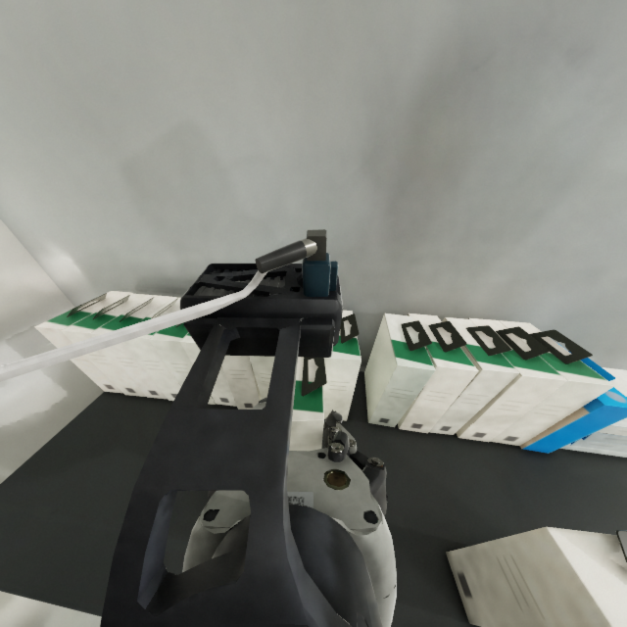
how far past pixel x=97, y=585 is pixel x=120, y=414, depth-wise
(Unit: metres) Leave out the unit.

0.132

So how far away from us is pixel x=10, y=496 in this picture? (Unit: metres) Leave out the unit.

0.233

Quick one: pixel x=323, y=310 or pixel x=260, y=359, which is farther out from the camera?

pixel x=260, y=359

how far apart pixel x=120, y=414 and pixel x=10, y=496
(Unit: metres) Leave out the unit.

0.113

